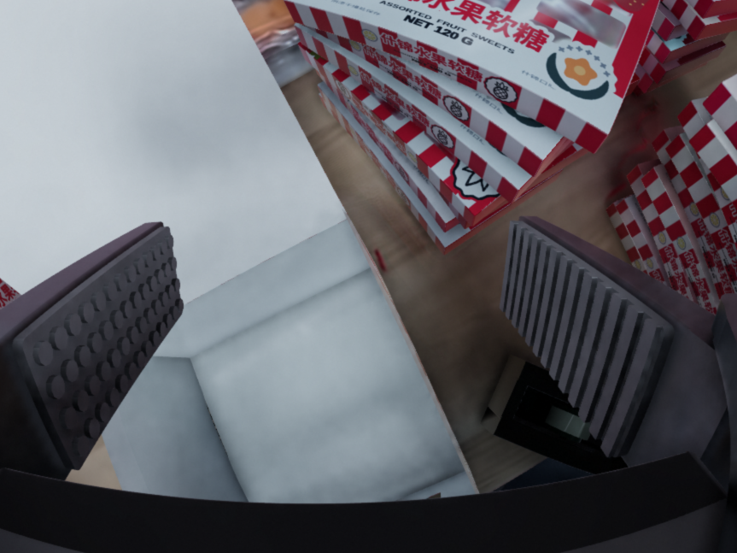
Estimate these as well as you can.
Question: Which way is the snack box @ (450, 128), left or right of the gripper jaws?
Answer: Right.

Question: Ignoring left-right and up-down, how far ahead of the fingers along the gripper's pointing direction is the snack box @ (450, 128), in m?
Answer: 0.157 meters more.

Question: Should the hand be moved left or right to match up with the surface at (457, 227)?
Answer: Hmm, right.

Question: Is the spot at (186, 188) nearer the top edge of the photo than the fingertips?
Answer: Yes.

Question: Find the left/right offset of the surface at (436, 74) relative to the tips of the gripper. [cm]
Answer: Just about 5.5 centimeters to the right.

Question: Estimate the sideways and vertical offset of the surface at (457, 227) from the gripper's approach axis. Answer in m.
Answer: Shift 0.093 meters to the right and 0.050 meters down.

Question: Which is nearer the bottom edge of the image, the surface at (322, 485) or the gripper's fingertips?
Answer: The surface at (322, 485) is closer to the bottom edge than the gripper's fingertips.

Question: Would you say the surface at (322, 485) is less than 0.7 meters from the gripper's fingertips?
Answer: yes

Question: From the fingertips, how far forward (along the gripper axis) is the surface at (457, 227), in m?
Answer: 0.222 meters from the fingertips.

